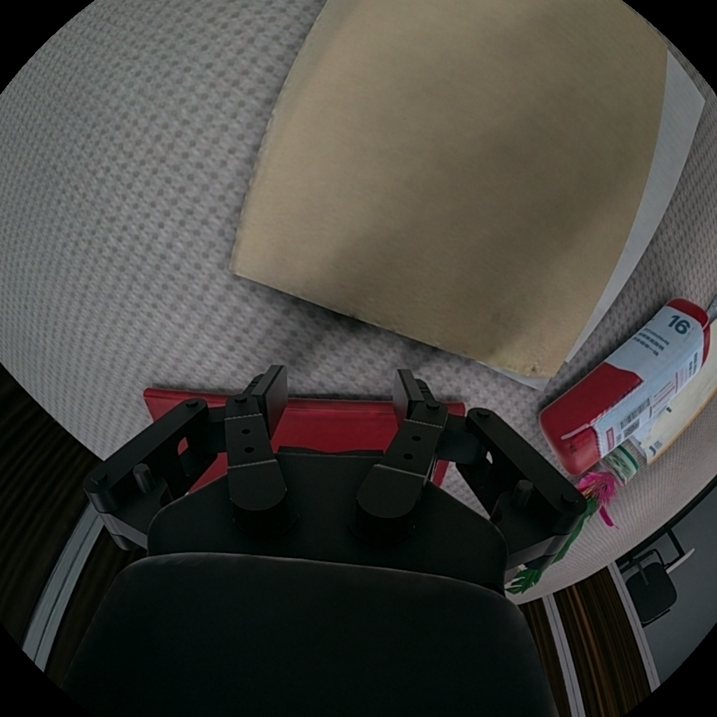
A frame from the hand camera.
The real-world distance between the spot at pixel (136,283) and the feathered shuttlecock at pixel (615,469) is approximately 39.0 centimeters.
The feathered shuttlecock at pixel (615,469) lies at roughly 19.2 centimeters from the camera.
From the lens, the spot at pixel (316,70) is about 8.9 centimeters away.
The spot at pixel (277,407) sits 13.5 centimeters from the camera.
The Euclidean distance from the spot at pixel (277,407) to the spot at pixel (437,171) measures 12.7 centimeters.
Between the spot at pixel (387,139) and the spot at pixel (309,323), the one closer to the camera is the spot at pixel (387,139).
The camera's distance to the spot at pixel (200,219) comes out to 13.2 centimeters.
